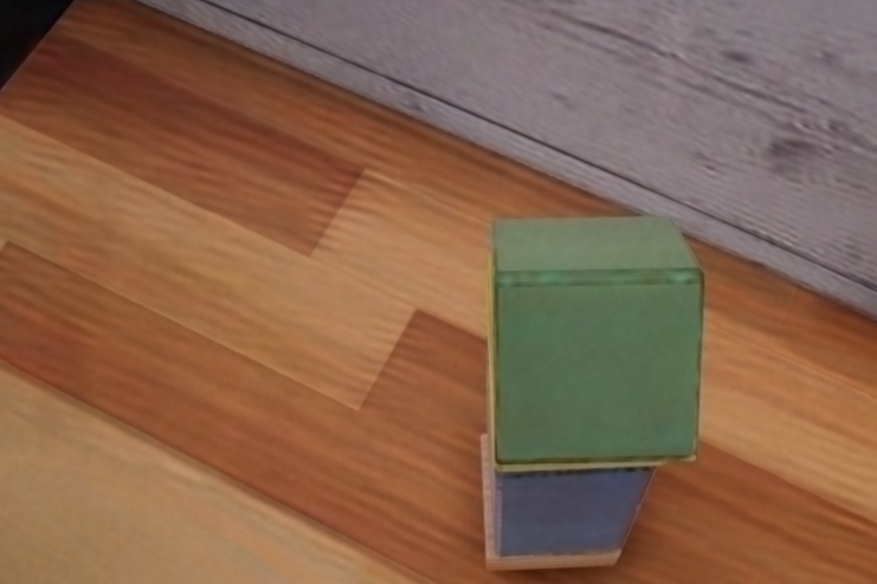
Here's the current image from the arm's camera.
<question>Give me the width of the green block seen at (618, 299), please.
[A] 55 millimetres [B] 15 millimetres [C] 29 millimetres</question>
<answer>C</answer>
